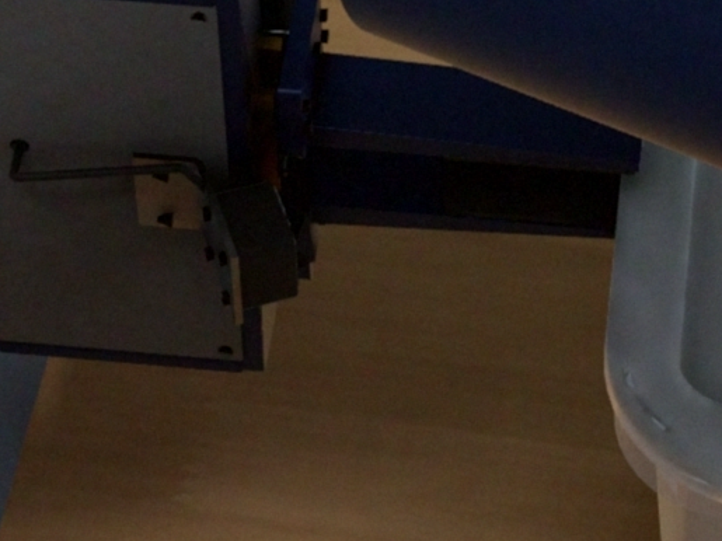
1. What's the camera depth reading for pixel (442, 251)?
1.31 m
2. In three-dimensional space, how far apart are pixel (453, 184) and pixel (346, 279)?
0.19 m
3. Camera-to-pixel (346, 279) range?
1.30 m
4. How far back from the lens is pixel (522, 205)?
1.12 m
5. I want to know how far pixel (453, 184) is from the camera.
1.12 m
